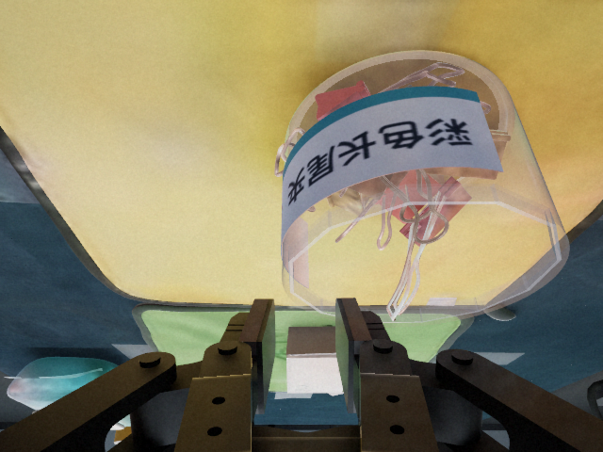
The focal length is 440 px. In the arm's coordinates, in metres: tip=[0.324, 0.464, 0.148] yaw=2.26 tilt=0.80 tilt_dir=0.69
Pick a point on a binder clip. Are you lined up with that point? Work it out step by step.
Binder clip: pixel (404, 230)
Where the gripper would land if lowered straight down: (303, 179)
Error right in the picture: about 0.043 m
Error up in the picture: about -0.015 m
Picture right, in the arm's axes = (cos(yaw), sin(yaw)) = (cos(2.26), sin(2.26)) = (-0.636, 0.772)
Picture up, in the arm's axes = (-sin(yaw), cos(yaw)) = (-0.772, -0.636)
Move = error right * picture right + error up * picture up = 0.043 * (-0.636, 0.772) + (-0.015) * (-0.772, -0.636) = (-0.016, 0.043) m
Goal = tip + move = (0.324, 0.464) + (-0.016, 0.043) = (0.308, 0.507) m
Distance to move = sqrt((-0.016)^2 + 0.043^2) = 0.046 m
Lined up (within 0.02 m)? 0.046 >= 0.02, so no
